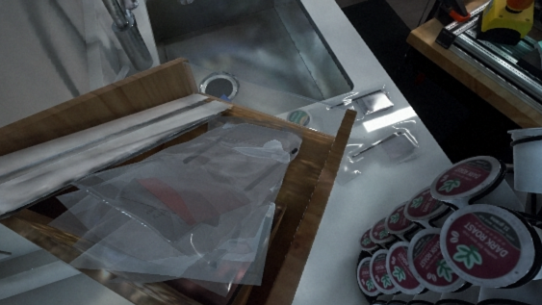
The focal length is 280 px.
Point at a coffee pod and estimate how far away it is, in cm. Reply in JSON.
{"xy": [469, 178], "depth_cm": 21.6}
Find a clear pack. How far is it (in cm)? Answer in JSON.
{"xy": [240, 261], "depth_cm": 10.0}
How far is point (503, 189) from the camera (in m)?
0.206
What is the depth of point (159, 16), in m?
0.909
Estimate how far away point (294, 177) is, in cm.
25.0
